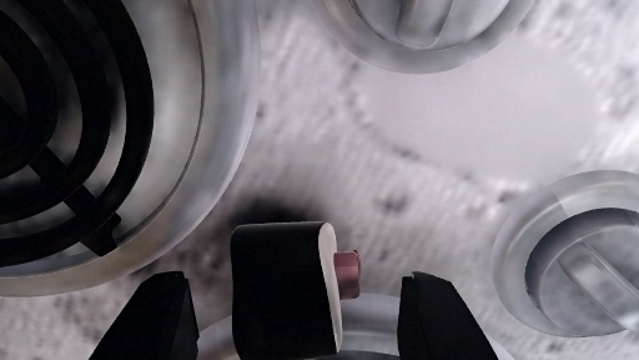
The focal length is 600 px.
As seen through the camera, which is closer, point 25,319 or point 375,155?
point 375,155

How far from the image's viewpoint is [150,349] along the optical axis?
4.79 inches

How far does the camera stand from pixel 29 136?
133mm

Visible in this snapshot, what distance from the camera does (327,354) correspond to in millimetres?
143

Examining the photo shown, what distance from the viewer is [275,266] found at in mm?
138

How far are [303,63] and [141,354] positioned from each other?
0.074m

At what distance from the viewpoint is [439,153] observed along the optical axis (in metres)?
0.155

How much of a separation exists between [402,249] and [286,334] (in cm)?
4.6

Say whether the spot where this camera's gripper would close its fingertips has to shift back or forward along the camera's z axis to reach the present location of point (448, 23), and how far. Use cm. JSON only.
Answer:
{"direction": "back", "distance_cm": 2.3}

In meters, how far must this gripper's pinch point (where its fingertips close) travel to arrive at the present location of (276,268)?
0.016

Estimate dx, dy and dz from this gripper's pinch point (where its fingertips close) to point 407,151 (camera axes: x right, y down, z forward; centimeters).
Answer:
(2.8, -3.7, 0.4)

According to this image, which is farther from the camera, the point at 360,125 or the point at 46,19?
the point at 360,125

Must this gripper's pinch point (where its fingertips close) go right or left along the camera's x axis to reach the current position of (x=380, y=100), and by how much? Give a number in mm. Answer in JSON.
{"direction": "right", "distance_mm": 20}

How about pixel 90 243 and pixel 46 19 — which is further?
pixel 90 243

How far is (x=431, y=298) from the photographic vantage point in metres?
0.136

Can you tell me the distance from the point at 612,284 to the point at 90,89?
132 mm

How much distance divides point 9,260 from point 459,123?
11.6 centimetres

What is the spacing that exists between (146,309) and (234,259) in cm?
2.2

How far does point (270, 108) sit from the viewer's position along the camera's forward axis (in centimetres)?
14.9

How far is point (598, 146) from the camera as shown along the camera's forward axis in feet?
0.505

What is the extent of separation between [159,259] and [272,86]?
6.1 centimetres

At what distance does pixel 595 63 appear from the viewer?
0.472ft

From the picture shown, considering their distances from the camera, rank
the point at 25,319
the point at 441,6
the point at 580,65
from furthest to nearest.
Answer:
1. the point at 25,319
2. the point at 580,65
3. the point at 441,6

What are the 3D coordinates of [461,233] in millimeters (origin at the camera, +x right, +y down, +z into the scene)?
(39, 15, 166)

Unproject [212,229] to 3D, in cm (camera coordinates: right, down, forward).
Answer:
(-2.9, 1.4, 16.5)

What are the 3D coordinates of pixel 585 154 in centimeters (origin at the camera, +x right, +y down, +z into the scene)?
(6.9, -0.7, 15.5)

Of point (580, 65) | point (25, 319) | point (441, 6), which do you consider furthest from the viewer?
point (25, 319)
